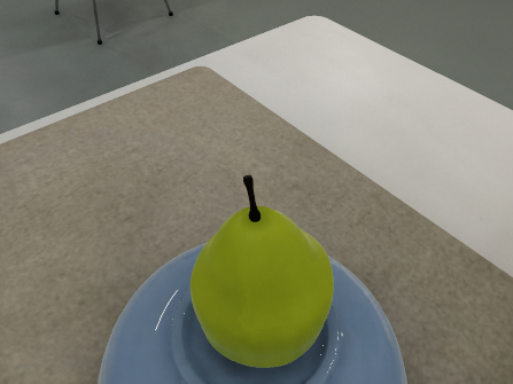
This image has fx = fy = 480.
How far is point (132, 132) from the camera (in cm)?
50.2
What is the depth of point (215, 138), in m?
0.498
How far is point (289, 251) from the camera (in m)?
0.206
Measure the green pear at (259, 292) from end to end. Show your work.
True size: about 6.9 cm
Opposite edges: (223, 355), (298, 226)
Size in the image = sqrt((298 - 223)^2 + (355 - 226)^2) = 149 px
